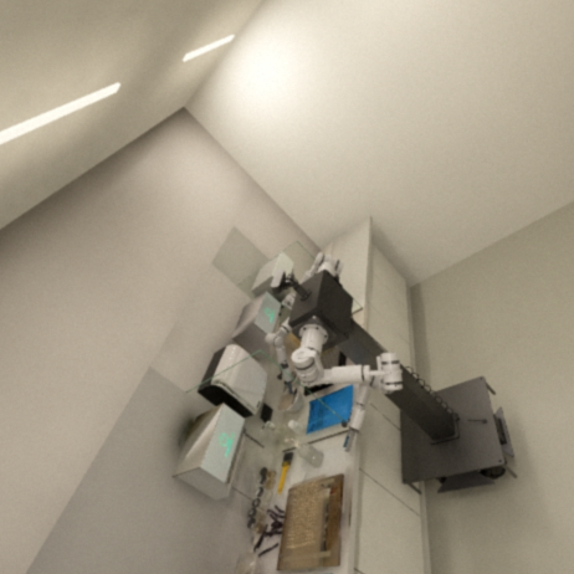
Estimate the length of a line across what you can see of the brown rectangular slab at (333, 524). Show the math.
True span: about 37.0 cm
Edges: (331, 566), (336, 474)
Span in the image = sqrt((336 - 331)^2 + (566 - 474)^2) = 92 px
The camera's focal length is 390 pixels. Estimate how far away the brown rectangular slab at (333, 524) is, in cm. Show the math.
Depth = focal length * true span / span in the image = 390 * 37.0 / 92 = 156.8 cm
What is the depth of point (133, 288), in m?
2.09
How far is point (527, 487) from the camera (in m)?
2.02
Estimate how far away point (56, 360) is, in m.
1.64
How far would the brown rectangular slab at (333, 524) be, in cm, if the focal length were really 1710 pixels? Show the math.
Depth = focal length * true span / span in the image = 1710 * 37.0 / 92 = 687.7 cm
